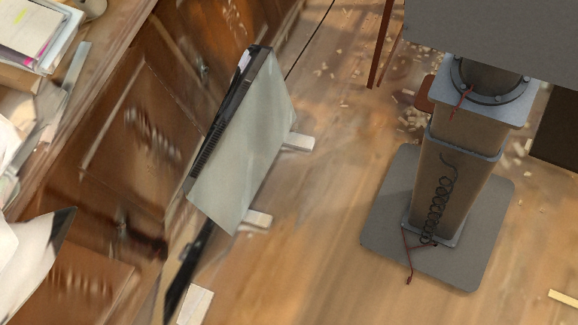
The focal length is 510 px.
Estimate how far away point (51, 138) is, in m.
1.157
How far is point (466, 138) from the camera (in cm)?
100.5
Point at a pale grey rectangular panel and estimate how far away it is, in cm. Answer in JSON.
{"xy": [223, 165], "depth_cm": 153.8}
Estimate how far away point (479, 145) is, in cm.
100.5
